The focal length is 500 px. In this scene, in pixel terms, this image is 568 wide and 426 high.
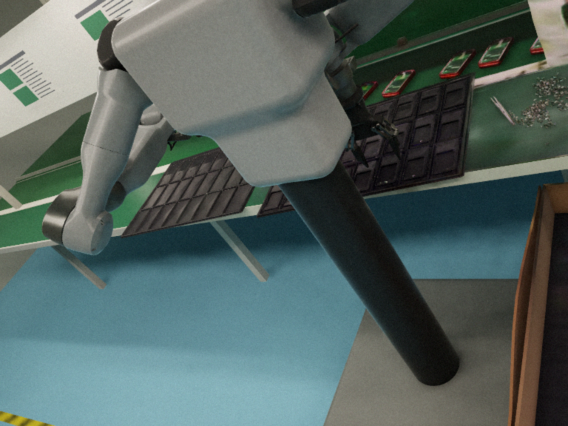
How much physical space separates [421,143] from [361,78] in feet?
1.94

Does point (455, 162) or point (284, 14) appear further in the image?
point (455, 162)

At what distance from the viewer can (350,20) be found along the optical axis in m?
0.93

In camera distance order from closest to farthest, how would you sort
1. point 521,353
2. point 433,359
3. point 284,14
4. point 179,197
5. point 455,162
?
point 284,14
point 521,353
point 455,162
point 433,359
point 179,197

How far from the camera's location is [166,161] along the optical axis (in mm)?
2181

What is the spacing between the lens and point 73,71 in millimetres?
1837

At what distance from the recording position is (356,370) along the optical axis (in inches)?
57.83

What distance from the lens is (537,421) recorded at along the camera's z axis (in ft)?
2.91

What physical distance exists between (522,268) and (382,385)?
0.56 metres

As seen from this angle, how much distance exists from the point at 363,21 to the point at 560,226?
2.177 ft

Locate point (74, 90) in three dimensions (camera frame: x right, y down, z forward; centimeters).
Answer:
(-80.4, -46.9, 191.6)

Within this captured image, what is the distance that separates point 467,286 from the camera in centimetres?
147.5

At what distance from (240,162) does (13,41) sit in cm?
139.8

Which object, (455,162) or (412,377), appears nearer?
(455,162)

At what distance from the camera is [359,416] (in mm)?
1359

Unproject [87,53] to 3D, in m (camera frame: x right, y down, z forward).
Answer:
(-0.685, -0.556, 1.743)

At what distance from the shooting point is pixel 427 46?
165.6 centimetres
